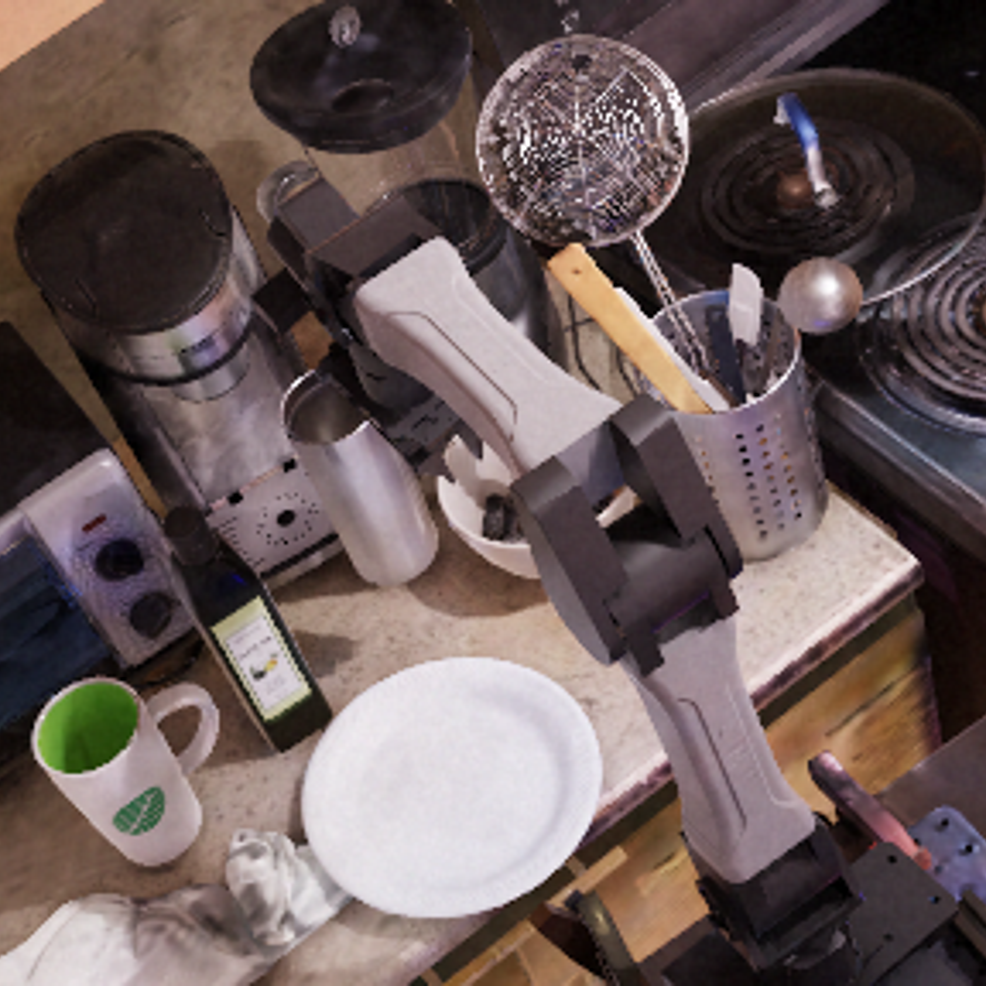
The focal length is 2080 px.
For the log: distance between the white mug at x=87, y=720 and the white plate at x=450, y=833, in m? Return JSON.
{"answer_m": 0.28}
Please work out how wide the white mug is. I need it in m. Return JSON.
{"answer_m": 0.12}
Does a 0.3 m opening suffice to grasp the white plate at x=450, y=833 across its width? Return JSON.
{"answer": true}
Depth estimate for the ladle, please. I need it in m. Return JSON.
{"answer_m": 1.45}
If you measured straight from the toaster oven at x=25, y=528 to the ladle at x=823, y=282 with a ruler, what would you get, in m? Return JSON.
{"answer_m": 0.60}
